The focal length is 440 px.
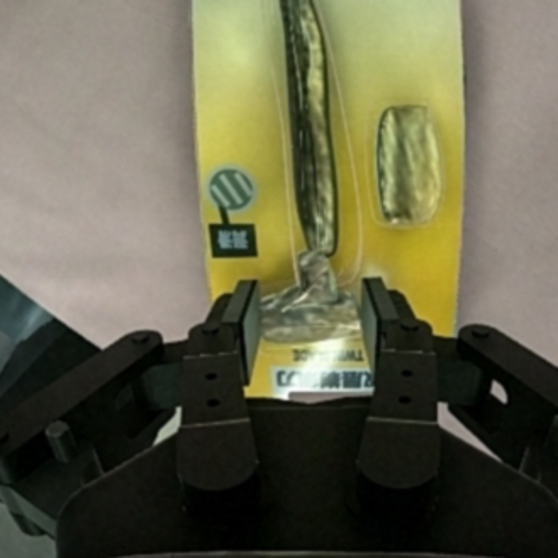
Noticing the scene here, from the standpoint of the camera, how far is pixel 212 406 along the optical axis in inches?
3.14

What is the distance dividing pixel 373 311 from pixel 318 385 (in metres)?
0.065

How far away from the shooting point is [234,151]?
0.146 meters

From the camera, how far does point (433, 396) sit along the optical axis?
7.5 cm

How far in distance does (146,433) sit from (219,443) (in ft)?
0.172

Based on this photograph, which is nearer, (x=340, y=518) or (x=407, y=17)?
(x=340, y=518)

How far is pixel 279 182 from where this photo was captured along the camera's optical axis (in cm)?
14.9

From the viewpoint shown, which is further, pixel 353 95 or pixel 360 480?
pixel 353 95

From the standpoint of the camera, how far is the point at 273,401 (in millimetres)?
89

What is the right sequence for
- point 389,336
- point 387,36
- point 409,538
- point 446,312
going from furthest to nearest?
point 446,312 → point 387,36 → point 389,336 → point 409,538

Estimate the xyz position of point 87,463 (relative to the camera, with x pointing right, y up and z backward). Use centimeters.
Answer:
(-3.9, -3.8, -7.7)

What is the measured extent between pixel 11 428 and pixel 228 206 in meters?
0.104

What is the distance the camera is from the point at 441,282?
0.159m

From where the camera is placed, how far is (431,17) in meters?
0.124

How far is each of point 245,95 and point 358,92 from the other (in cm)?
3.9

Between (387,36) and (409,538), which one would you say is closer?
(409,538)

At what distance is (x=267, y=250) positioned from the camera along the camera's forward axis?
0.158 meters

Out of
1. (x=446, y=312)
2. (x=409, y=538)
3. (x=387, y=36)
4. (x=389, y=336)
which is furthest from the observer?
(x=446, y=312)

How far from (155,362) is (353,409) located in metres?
0.053

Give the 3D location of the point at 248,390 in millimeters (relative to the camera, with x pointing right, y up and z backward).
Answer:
(-13, -48, -182)

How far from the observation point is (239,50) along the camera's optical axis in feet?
0.437

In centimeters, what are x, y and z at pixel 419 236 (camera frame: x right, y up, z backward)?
(5.1, 1.5, -15.3)
